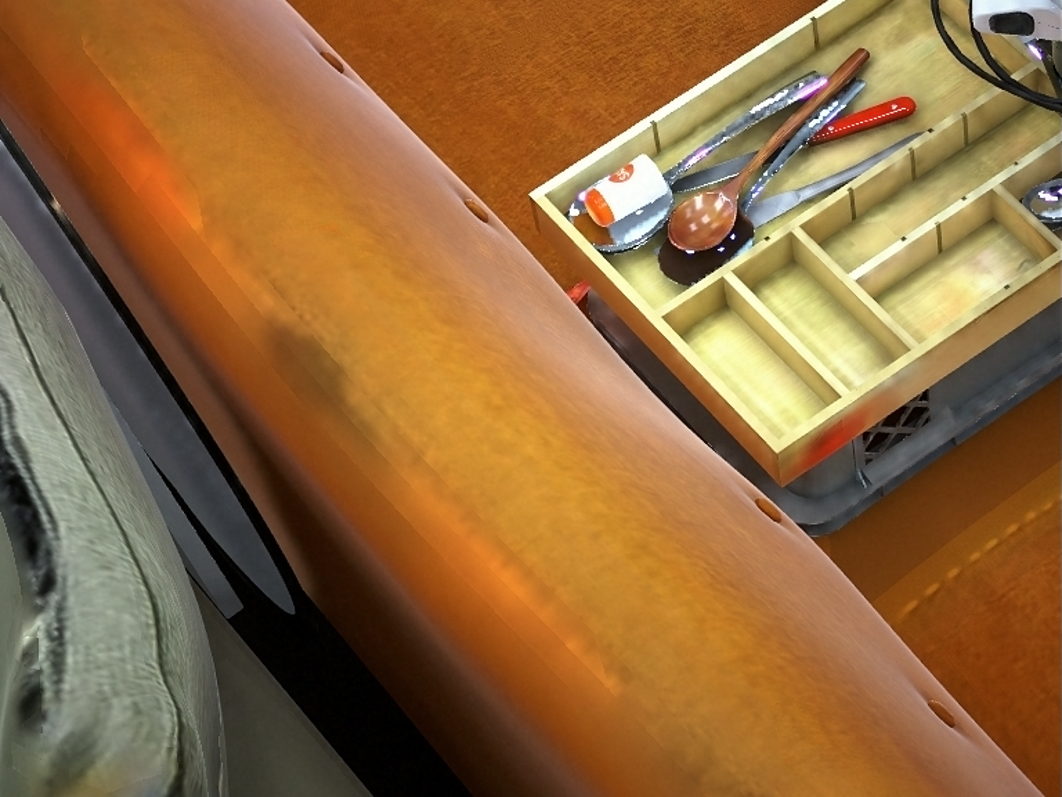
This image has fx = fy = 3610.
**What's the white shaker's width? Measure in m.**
0.03m

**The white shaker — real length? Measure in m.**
0.06m

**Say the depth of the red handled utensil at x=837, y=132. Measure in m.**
2.68m

